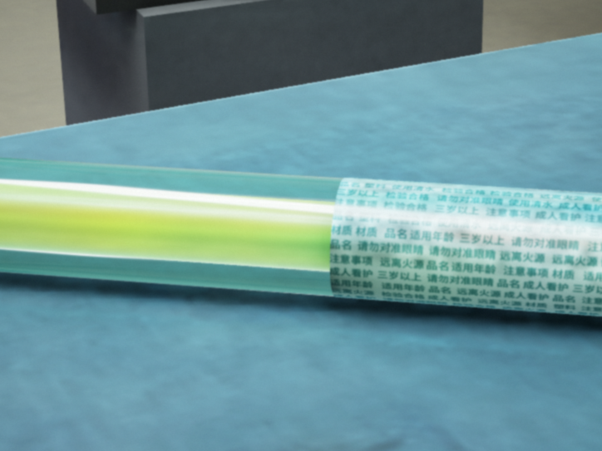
Question: which is nearer, point x=238, y=435 or point x=426, y=161
[A] point x=238, y=435
[B] point x=426, y=161
Answer: A

Question: Estimate depth: point x=117, y=288.
[A] 26.6 centimeters
[B] 43.7 centimeters
Answer: B

Question: What's the camera depth reading for point x=239, y=313?
[A] 66.3 centimeters
[B] 103.6 centimeters
[C] 27.1 centimeters
[D] 42.4 centimeters
Answer: D

Question: the depth at point x=545, y=218?
[A] 70.0 centimeters
[B] 121.2 centimeters
[C] 40.4 centimeters
[D] 210.1 centimeters
Answer: C

Question: Report the depth value at point x=589, y=267.
[A] 21.8 centimeters
[B] 40.0 centimeters
[C] 73.5 centimeters
[D] 11.9 centimeters
Answer: B

Question: For the log: distance between point x=117, y=288 and point x=239, y=313?
[A] 11.8 centimeters
[B] 3.4 centimeters
[C] 6.4 centimeters
[D] 1.9 centimeters
Answer: B

Question: how far away is point x=223, y=393 from the camera in this shot
[A] 107.7 centimeters
[B] 64.8 centimeters
[C] 39.0 centimeters
[D] 179.0 centimeters
Answer: C

